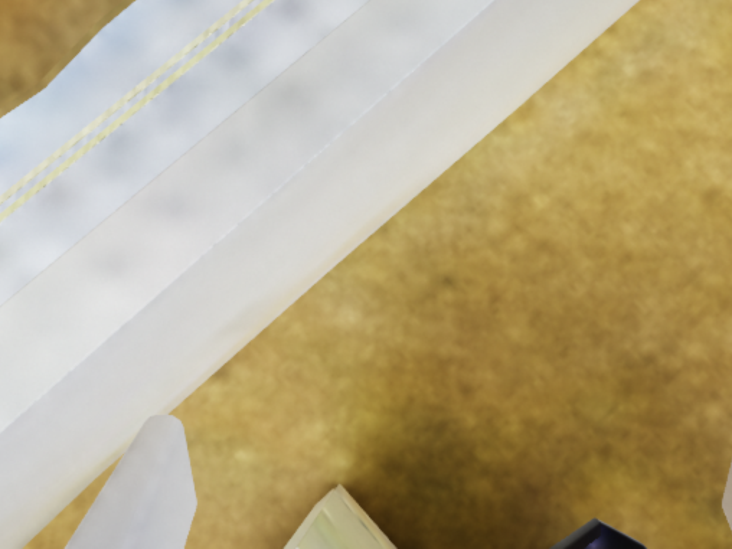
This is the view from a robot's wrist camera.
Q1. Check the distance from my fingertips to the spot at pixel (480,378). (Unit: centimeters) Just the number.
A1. 31.3

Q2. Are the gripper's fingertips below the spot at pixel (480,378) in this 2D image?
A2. yes

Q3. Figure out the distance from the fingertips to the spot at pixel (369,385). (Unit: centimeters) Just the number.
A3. 31.3

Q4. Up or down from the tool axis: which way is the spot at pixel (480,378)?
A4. down

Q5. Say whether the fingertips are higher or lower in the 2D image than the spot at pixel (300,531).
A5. higher

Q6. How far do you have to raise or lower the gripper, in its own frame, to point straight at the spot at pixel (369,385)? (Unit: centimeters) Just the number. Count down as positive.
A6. 18.6

